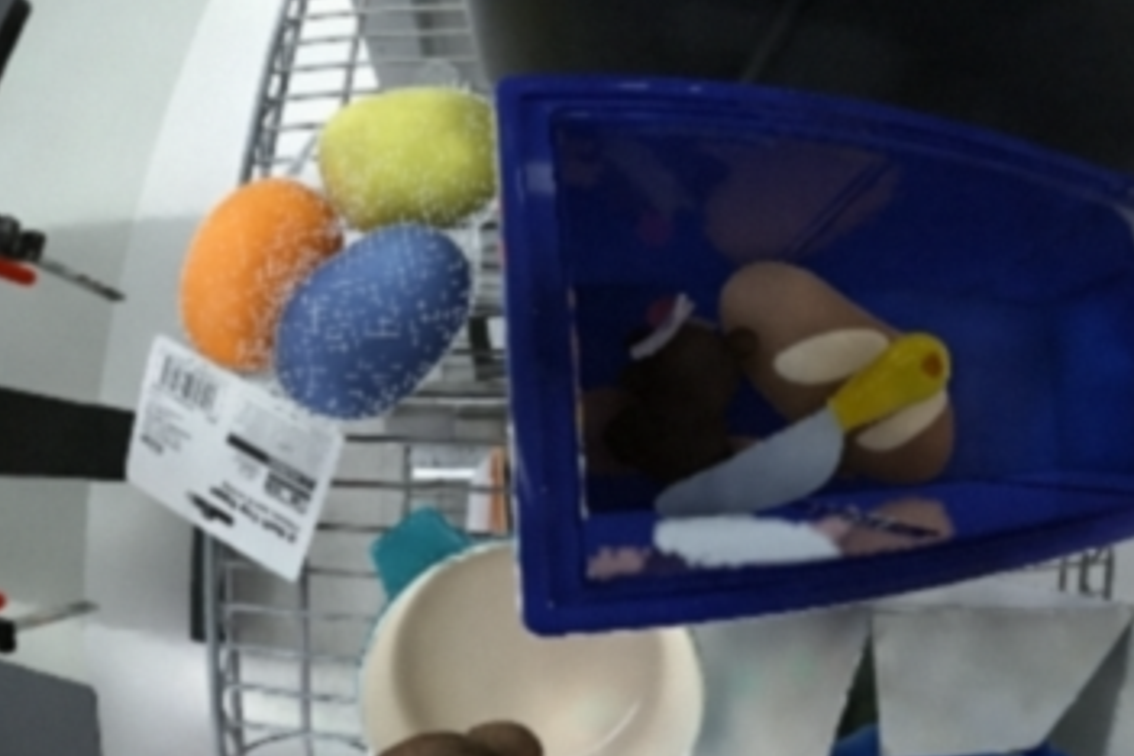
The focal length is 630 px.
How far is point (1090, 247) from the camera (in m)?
0.18
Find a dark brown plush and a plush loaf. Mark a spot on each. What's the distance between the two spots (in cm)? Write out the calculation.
Dark brown plush: pixel (683, 395), depth ≈ 22.2 cm
Plush loaf: pixel (806, 353), depth ≈ 21.6 cm
Offset across the image ≈ 5.2 cm
Depth offset = 22.2 − 21.6 = 0.6 cm
Distance = √(offset across the image² + depth offset²) = √(5.2² + 0.6²) = 5.2 cm
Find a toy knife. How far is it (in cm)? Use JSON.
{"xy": [757, 473], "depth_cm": 21.8}
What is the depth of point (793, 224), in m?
0.20
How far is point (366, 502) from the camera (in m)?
1.00
